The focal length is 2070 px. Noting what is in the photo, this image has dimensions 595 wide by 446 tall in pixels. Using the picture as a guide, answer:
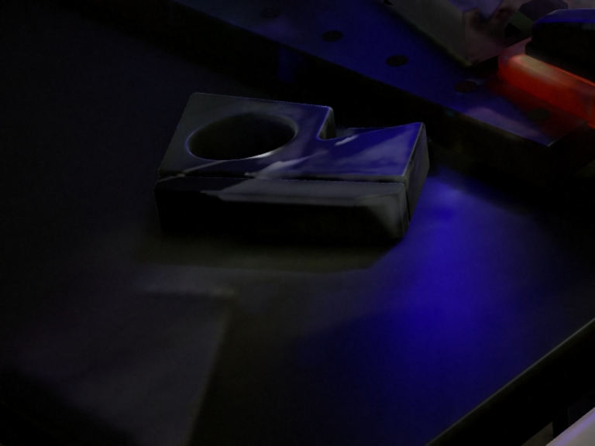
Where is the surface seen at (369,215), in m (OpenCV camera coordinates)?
(0.018, -0.002, 0.506)

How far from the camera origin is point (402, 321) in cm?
48.2

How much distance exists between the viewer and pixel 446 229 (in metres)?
0.512

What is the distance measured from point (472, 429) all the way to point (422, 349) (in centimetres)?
2.8

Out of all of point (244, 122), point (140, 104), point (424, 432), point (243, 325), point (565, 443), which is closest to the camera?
point (565, 443)

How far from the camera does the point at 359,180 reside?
51.0 centimetres

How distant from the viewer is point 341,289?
0.496m

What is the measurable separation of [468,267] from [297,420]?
2.60 inches

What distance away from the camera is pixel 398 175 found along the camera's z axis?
50.8cm

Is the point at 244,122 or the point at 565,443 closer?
the point at 565,443

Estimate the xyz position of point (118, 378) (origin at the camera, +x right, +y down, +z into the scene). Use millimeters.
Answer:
(-41, 36, 478)

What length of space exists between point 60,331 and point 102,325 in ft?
0.034

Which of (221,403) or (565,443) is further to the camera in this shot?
(221,403)

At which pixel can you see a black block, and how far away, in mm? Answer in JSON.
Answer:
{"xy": [263, 155], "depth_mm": 524}

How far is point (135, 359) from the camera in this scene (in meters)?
0.483

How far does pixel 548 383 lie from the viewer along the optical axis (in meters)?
0.467

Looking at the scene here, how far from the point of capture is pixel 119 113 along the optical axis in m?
0.581

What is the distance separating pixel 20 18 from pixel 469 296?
8.35 inches
